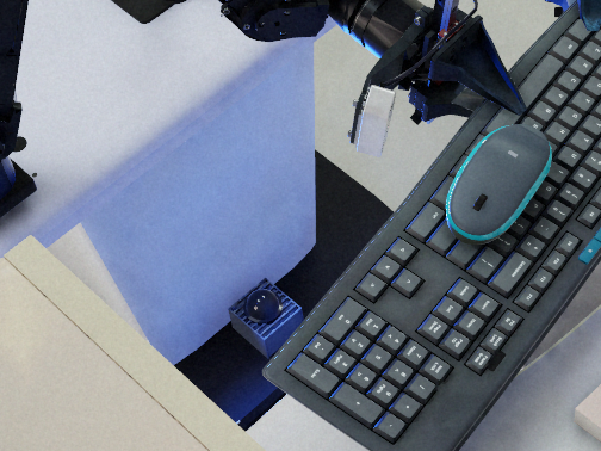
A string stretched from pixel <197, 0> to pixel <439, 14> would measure 0.38 m.
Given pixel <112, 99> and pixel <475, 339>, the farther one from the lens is pixel <112, 99>.
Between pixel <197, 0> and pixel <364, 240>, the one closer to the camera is pixel <197, 0>.
